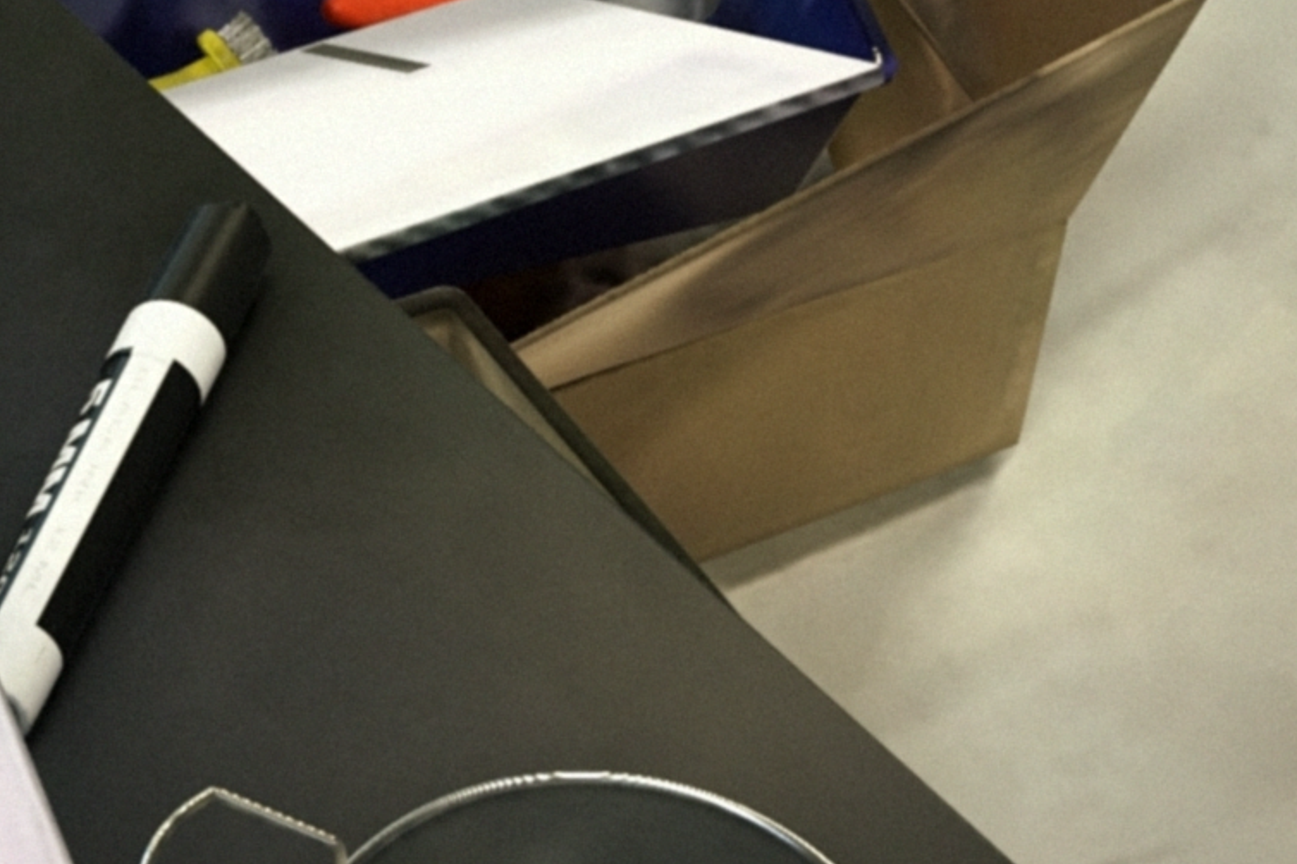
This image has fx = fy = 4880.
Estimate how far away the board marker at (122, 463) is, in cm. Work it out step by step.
Real size ≈ 1.7 cm
Opposite edges: (69, 437), (158, 482)
Apparent size = √((158 - 69)² + (482 - 437)²) = 100 px
Distance = focal length · real size / apparent size = 4880 · 1.7 / 100 = 83.0 cm
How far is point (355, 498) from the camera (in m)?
0.827
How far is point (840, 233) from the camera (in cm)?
168.4
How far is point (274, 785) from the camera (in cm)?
78.2
